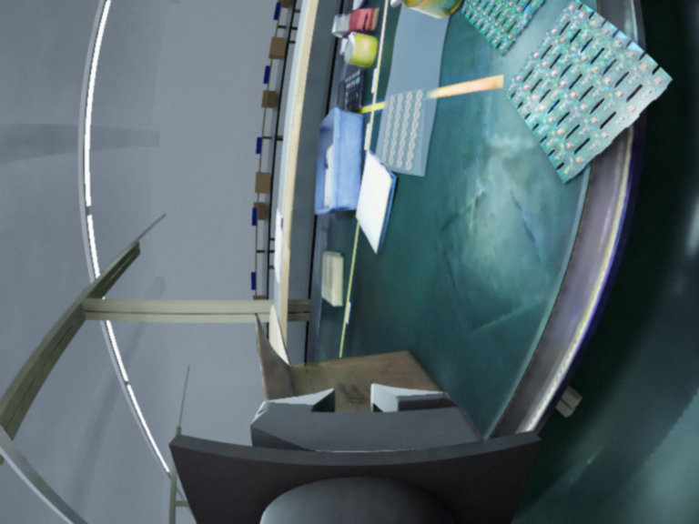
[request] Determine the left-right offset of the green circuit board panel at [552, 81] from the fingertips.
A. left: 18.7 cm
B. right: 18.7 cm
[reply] B.
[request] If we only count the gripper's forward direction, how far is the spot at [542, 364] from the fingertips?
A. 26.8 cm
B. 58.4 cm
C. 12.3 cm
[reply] C.
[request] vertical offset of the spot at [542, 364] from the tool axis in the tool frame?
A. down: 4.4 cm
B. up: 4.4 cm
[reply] A.
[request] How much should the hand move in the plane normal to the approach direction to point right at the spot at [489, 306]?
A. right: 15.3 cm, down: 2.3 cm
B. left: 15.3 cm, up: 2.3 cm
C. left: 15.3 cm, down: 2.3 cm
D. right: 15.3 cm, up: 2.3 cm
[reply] D.
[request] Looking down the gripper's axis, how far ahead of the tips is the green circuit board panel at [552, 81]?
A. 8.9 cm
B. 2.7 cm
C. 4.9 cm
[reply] C.
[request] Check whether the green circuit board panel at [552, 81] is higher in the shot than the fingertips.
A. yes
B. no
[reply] A.
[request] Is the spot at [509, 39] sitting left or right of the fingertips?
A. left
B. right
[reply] B.
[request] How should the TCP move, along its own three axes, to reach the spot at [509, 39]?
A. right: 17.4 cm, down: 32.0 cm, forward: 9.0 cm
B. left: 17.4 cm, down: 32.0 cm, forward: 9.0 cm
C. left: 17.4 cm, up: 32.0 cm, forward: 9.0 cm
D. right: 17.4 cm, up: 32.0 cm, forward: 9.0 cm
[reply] D.
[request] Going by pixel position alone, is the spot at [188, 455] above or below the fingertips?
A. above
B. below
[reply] B.
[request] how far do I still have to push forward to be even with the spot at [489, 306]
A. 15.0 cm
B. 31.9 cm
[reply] A.
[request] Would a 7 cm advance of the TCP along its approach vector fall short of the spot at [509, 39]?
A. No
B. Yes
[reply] B.
